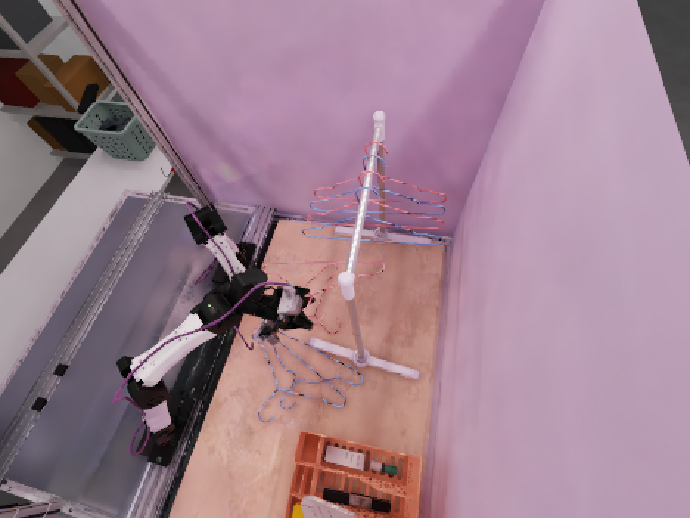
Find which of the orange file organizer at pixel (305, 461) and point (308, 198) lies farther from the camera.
point (308, 198)
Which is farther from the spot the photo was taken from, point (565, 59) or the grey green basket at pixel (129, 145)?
the grey green basket at pixel (129, 145)
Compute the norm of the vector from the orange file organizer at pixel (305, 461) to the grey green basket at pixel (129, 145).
161.7 cm
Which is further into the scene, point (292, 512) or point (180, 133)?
point (180, 133)
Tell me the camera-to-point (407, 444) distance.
99.5 cm
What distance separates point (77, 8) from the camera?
83.5 cm
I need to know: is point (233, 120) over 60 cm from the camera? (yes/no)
yes
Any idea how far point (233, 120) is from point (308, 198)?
40.4 cm
